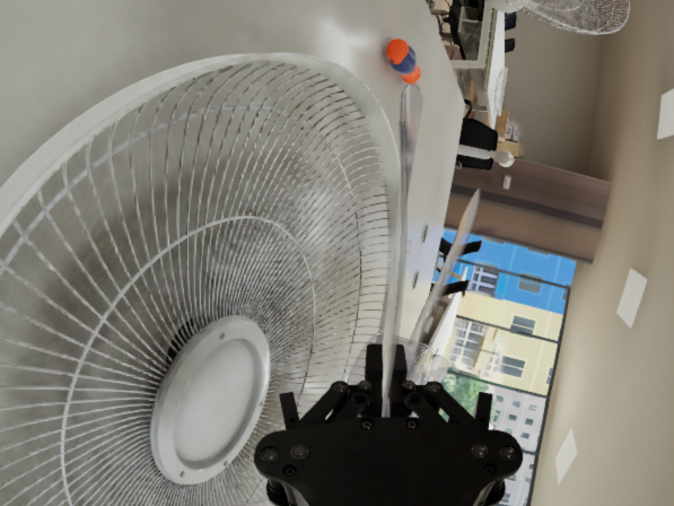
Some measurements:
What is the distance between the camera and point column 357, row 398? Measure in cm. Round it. 14
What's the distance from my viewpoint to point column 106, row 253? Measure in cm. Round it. 16
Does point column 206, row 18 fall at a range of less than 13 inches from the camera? Yep.
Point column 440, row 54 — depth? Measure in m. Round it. 0.70
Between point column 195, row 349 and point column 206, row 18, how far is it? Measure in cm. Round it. 19
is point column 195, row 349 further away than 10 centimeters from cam Yep.
